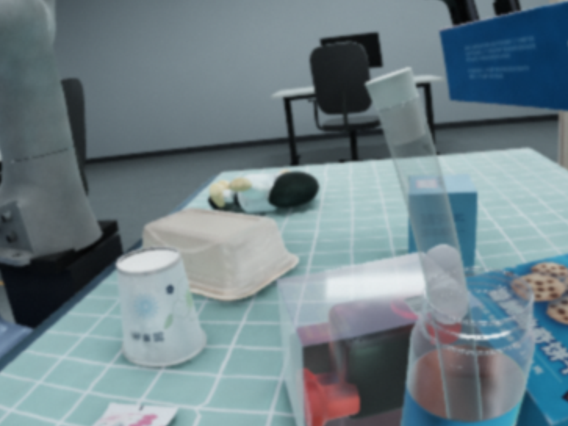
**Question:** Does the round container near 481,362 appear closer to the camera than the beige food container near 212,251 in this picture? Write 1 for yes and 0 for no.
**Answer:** 1

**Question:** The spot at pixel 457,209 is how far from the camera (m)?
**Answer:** Somewhere near 0.437m.

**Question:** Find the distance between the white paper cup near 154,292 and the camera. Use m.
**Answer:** The depth is 0.341m.

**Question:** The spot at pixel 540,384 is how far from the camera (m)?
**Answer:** Its depth is about 0.216m.

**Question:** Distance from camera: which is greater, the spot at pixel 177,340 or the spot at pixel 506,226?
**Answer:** The spot at pixel 506,226, I'd say.

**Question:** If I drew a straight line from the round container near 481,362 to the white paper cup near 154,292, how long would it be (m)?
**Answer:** Around 0.241m.

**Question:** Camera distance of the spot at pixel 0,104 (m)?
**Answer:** It's roughly 0.521m from the lens.

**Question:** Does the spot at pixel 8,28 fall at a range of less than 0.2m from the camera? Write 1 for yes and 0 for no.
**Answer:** 0

